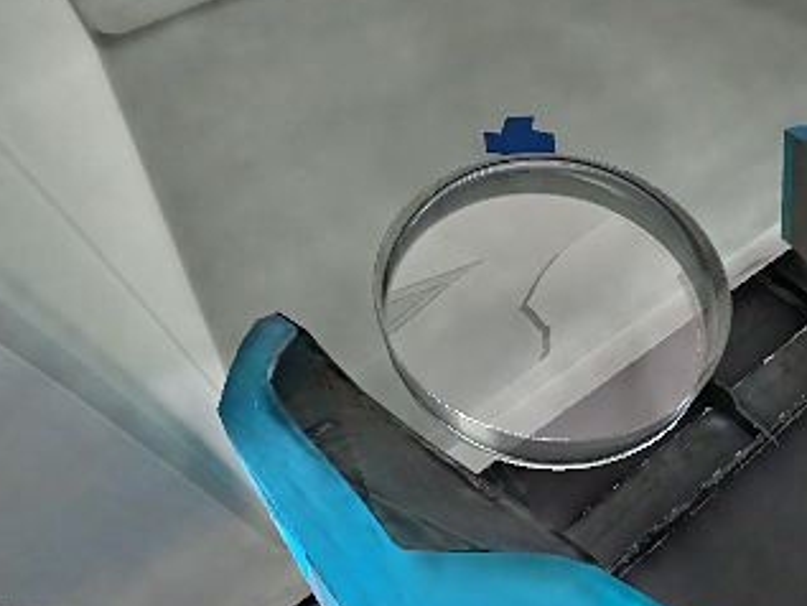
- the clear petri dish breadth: 9.3 centimeters
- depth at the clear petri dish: 15.5 centimeters
